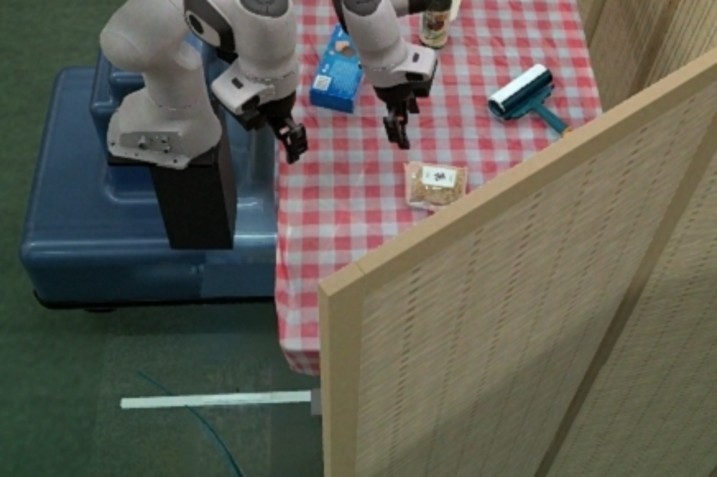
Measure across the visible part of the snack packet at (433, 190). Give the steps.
Real span ≈ 9.4 cm
Opposite edges: (431, 210), (436, 164)
Apparent span = √((436 - 431)² + (210 - 164)²) = 46 px
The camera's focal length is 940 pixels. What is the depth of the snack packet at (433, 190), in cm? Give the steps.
Depth = focal length · real span / apparent span = 940 · 9.4 / 46 = 192.1 cm
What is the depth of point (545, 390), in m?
1.421
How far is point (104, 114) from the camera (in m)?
2.028
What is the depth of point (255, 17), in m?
1.291
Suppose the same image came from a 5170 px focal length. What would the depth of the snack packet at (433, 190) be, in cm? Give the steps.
Depth = focal length · real span / apparent span = 5170 · 9.4 / 46 = 1056.5 cm
